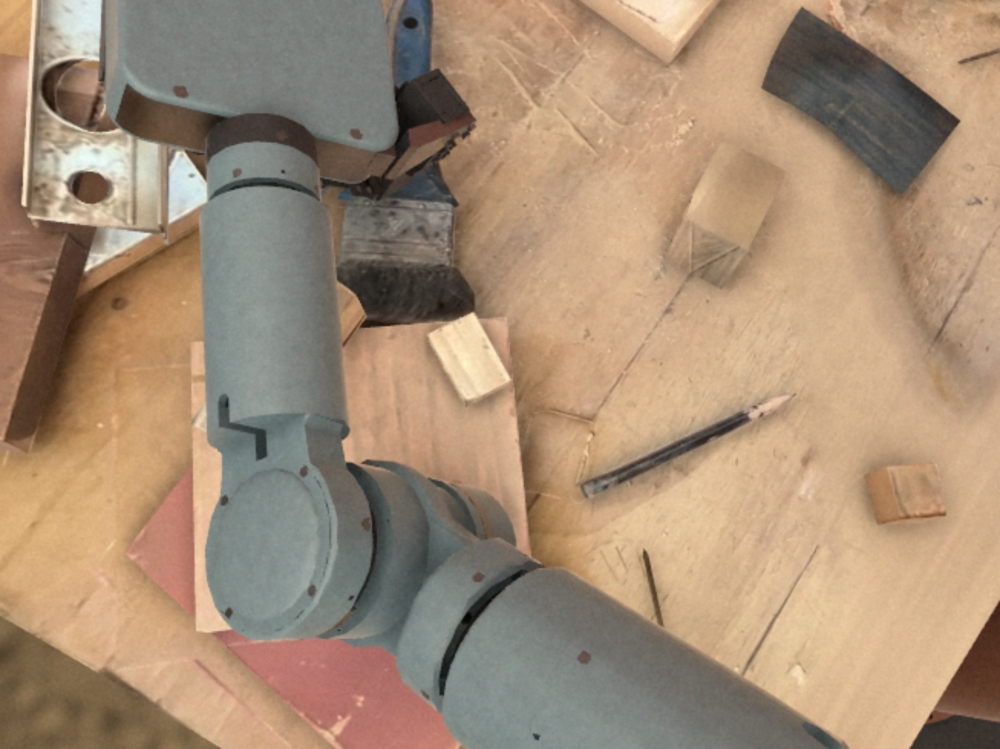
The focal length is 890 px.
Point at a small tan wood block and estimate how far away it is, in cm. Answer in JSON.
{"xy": [706, 232], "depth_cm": 46.2}
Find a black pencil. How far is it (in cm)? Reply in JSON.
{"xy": [680, 448], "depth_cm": 45.8}
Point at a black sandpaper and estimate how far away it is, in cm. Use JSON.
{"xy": [901, 126], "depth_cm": 52.4}
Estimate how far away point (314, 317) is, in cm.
31.2
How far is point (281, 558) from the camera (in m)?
0.285
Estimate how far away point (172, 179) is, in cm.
46.4
